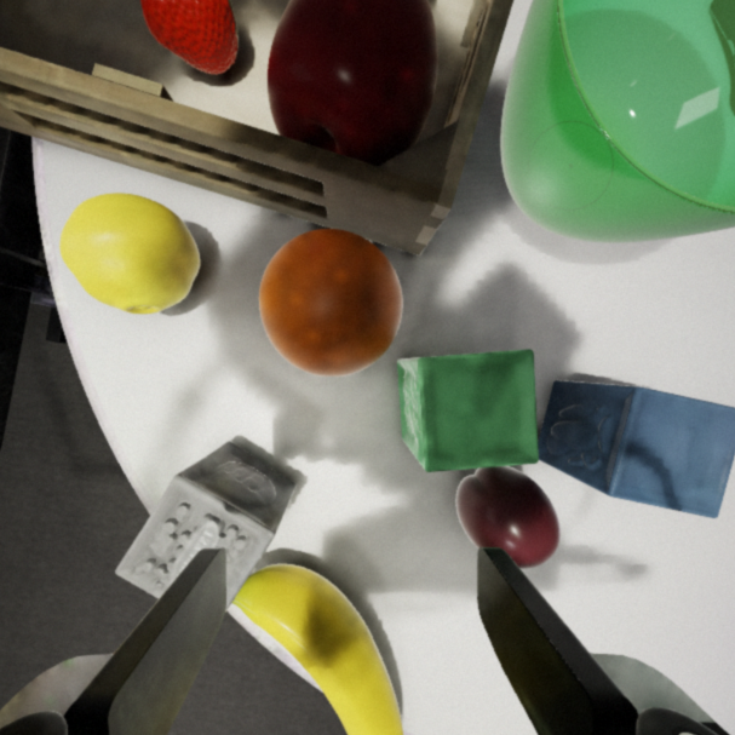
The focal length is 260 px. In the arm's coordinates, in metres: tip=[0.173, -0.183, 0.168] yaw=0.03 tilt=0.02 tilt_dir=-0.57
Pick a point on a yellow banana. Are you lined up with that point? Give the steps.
Yellow banana: pixel (336, 646)
Spot straight below the gripper: (350, 457)
Offset right in the picture ≈ -0.009 m
Offset up in the picture ≈ -0.092 m
Picture right, in the arm's axes = (cos(yaw), sin(yaw)) = (cos(0.03), sin(0.03)) = (1.000, 0.030)
Picture up, in the arm's axes = (-sin(yaw), cos(yaw)) = (-0.030, 1.000)
Move = offset right × picture right + offset up × picture up = -0.009 × (1.000, 0.030) + (-0.092) × (-0.030, 1.000) = (-0.006, -0.092) m
Target = tip + move = (0.173, -0.183) + (-0.006, -0.092) = (0.167, -0.275) m
Length of the move = √((-0.006)² + (-0.092)²) = 0.092 m
Lined up (within 0.02 m)? 0.092 ≥ 0.02, so no
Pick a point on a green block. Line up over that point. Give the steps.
Green block: pixel (495, 425)
Spot straight below the gripper: (350, 457)
Offset right in the picture ≈ 0.068 m
Offset up in the picture ≈ 0.034 m
Picture right, in the arm's axes = (cos(yaw), sin(yaw)) = (cos(0.03), sin(0.03)) = (1.000, 0.030)
Picture up, in the arm's axes = (-sin(yaw), cos(yaw)) = (-0.030, 1.000)
Move = offset right × picture right + offset up × picture up = 0.068 × (1.000, 0.030) + 0.034 × (-0.030, 1.000) = (0.067, 0.036) m
Target = tip + move = (0.173, -0.183) + (0.067, 0.036) = (0.240, -0.147) m
Length of the move = √(0.067² + 0.036²) = 0.076 m
Lined up to begin with (within 0.02 m)? 0.076 ≥ 0.02, so no
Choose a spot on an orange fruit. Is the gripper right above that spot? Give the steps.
Orange fruit: pixel (329, 294)
Spot straight below the gripper: (350, 457)
Offset right in the picture ≈ -0.009 m
Offset up in the picture ≈ 0.089 m
Picture right, in the arm's axes = (cos(yaw), sin(yaw)) = (cos(0.03), sin(0.03)) = (1.000, 0.030)
Picture up, in the arm's axes = (-sin(yaw), cos(yaw)) = (-0.030, 1.000)
Move = offset right × picture right + offset up × picture up = -0.009 × (1.000, 0.030) + 0.089 × (-0.030, 1.000) = (-0.012, 0.089) m
Target = tip + move = (0.173, -0.183) + (-0.012, 0.089) = (0.161, -0.094) m
Length of the move = √((-0.012)² + 0.089²) = 0.090 m
Lined up (within 0.02 m)? 0.090 ≥ 0.02, so no
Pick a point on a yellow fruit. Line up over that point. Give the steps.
Yellow fruit: pixel (137, 276)
Spot straight below the gripper: (350, 457)
Offset right in the picture ≈ -0.103 m
Offset up in the picture ≈ 0.104 m
Picture right, in the arm's axes = (cos(yaw), sin(yaw)) = (cos(0.03), sin(0.03)) = (1.000, 0.030)
Picture up, in the arm's axes = (-sin(yaw), cos(yaw)) = (-0.030, 1.000)
Move = offset right × picture right + offset up × picture up = -0.103 × (1.000, 0.030) + 0.104 × (-0.030, 1.000) = (-0.106, 0.101) m
Target = tip + move = (0.173, -0.183) + (-0.106, 0.101) = (0.067, -0.082) m
Length of the move = √((-0.106)² + 0.101²) = 0.146 m
Lined up to begin with (within 0.02 m)? 0.146 ≥ 0.02, so no
